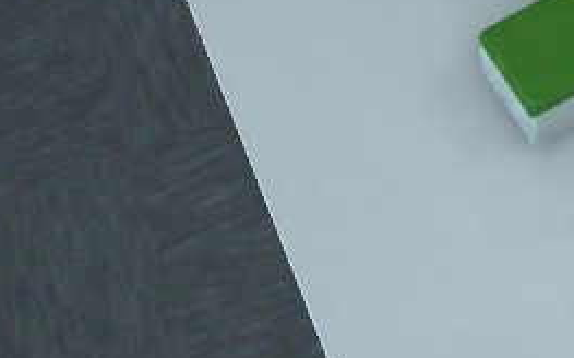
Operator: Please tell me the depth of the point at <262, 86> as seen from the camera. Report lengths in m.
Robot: It's 0.387 metres away.
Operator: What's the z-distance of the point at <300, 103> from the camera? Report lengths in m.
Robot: Roughly 0.379 metres.
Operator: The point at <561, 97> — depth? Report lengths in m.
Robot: Around 0.325 metres.
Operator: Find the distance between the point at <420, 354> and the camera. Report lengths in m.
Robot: The point at <420, 354> sits about 0.328 metres away.
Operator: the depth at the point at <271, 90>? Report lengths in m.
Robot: The camera is 0.385 metres from the point at <271, 90>.
